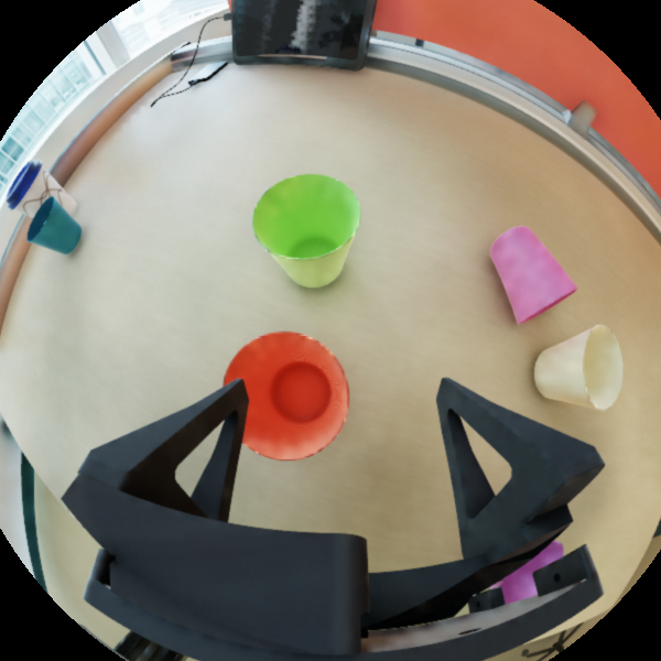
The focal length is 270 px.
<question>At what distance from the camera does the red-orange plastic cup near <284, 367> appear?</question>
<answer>The red-orange plastic cup near <284, 367> sits about 0.231m away.</answer>
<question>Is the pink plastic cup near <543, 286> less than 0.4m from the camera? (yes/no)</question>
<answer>yes</answer>
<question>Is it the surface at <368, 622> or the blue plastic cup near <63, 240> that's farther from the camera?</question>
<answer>The blue plastic cup near <63, 240>, I'd say.</answer>
